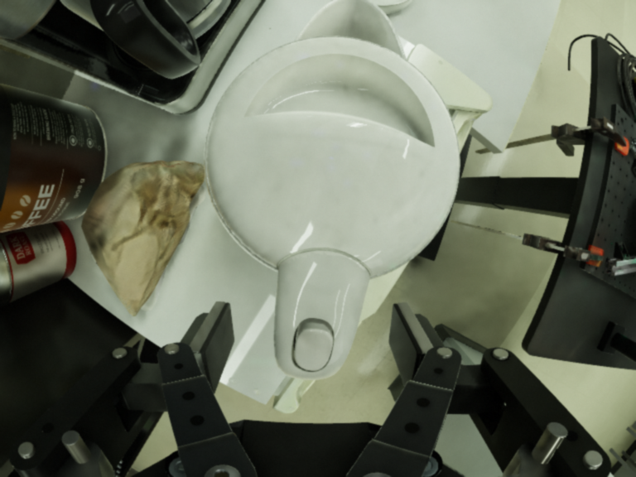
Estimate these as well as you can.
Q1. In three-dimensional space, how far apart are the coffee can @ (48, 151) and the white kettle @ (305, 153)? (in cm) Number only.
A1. 28.3

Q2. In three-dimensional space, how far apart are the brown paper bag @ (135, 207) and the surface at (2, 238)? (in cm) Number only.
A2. 18.1

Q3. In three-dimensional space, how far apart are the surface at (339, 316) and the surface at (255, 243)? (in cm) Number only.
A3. 4.4

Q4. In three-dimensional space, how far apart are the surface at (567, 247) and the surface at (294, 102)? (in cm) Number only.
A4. 43.0

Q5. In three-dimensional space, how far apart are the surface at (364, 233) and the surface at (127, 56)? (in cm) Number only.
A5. 32.3

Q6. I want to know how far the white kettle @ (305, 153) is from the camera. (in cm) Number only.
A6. 9.9

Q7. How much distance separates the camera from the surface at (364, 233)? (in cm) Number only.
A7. 10.9

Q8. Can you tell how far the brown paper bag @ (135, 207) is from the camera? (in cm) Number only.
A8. 25.5

